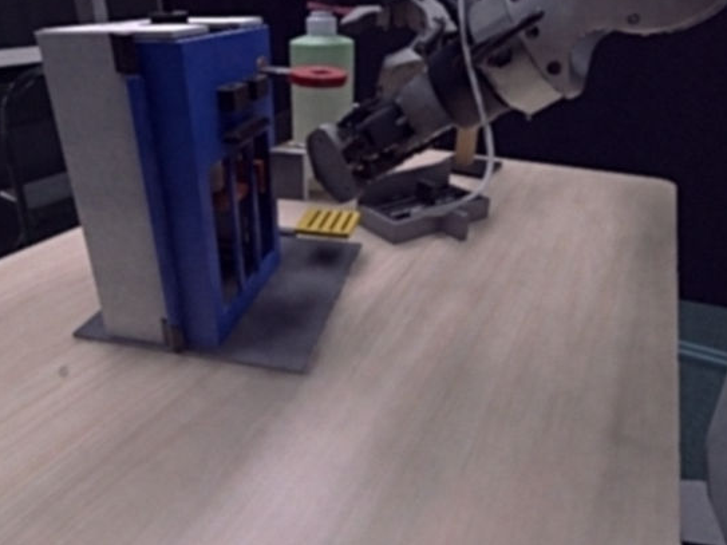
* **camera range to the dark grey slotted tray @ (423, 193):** 602 millimetres
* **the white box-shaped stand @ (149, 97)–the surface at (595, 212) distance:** 539 millimetres
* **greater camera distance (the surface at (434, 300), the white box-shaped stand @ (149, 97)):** the surface at (434, 300)
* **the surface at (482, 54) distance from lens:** 260 millimetres
